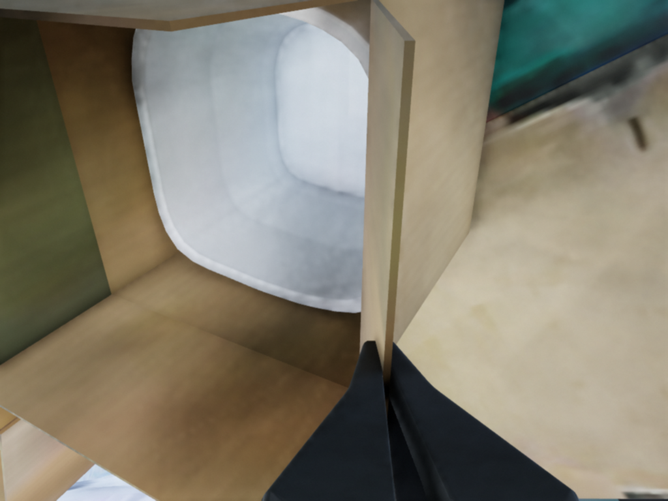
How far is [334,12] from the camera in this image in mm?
222

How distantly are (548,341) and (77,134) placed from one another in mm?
365

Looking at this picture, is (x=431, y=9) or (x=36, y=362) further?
(x=36, y=362)

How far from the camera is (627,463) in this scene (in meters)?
0.427

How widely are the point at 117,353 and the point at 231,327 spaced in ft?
0.202

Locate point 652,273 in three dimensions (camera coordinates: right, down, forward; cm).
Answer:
(21.8, 1.5, 34.7)

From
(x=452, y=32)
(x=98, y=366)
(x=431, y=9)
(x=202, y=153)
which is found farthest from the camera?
(x=202, y=153)

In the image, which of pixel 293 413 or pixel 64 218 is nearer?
pixel 293 413

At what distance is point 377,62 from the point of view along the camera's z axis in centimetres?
13.6

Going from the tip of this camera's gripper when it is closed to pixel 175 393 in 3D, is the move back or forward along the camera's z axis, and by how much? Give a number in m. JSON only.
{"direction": "forward", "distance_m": 0.099}

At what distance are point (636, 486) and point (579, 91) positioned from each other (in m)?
0.339

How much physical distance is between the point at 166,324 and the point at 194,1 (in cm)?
20.6

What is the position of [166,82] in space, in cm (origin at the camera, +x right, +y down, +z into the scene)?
(-10.1, -10.1, 30.5)

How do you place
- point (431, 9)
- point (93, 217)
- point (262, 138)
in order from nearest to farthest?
point (431, 9), point (93, 217), point (262, 138)

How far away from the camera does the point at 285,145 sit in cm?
39.7

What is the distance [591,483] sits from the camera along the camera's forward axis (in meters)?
0.454

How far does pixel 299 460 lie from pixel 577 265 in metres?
0.340

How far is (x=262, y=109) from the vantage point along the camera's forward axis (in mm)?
376

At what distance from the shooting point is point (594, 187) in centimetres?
34.0

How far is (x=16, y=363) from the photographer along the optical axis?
267mm

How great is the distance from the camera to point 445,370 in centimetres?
47.2

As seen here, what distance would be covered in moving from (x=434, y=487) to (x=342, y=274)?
236mm

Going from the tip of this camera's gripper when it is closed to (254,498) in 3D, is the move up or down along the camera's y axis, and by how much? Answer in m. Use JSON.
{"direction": "down", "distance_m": 0.066}

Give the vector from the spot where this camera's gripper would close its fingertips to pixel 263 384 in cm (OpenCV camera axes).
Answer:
(-4.8, 3.5, 10.4)

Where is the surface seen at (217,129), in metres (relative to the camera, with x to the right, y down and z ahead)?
(-0.080, -0.084, 0.351)

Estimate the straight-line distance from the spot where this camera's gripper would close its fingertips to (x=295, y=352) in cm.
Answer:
13.1

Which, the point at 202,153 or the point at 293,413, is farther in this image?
the point at 202,153
